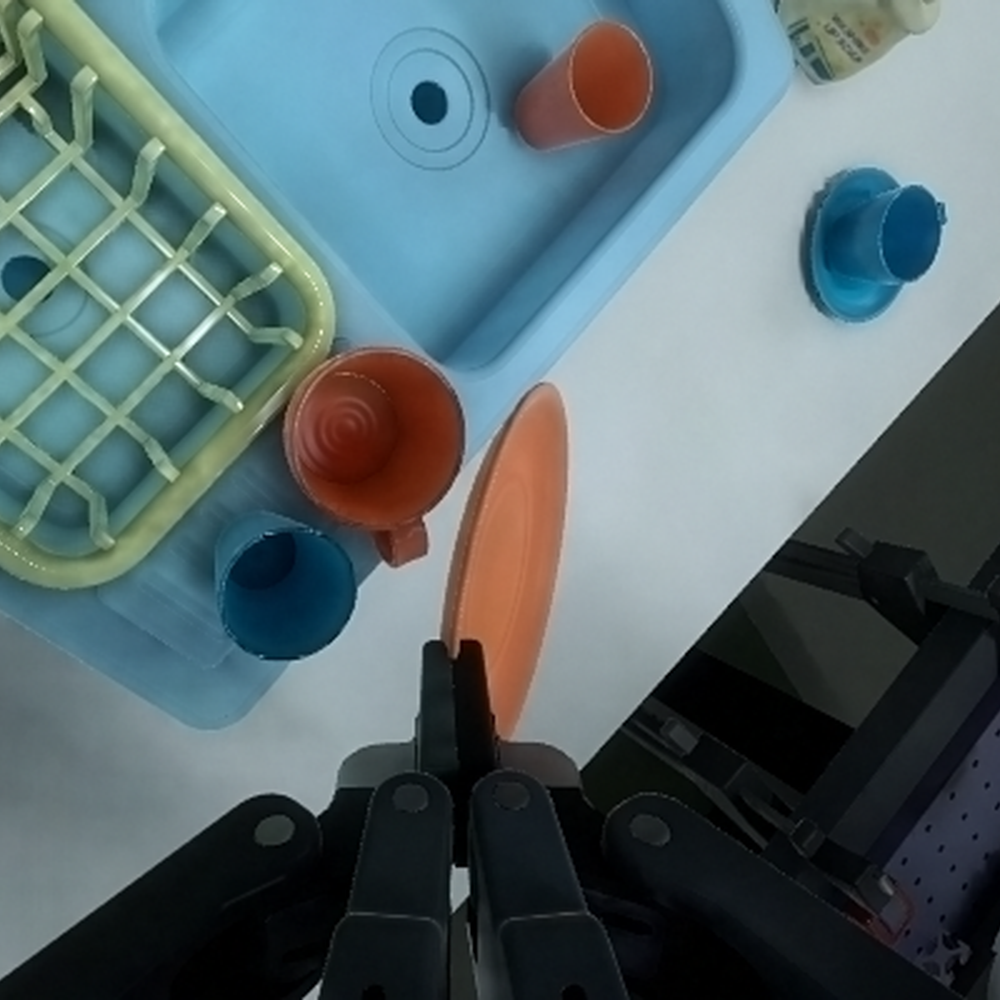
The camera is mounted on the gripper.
1. Gripper needs to face the orange cup at (351, 436). What's the shift across and up/down, in centimetres? Format: JSON Positive means right and up.
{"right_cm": -3.4, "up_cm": 1.2}
2. Along the gripper's forward direction, how far do the fingertips have left to the small blue cup at (276, 588), in centimetres? Format: JSON
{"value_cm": 10.3}
3. In gripper-forward terms, how far away is the orange cup at (351, 436) from the tips, in centimetres? Format: JSON
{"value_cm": 12.8}
4. gripper has to go right for the small blue cup at (276, 588)? Format: JSON
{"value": false}
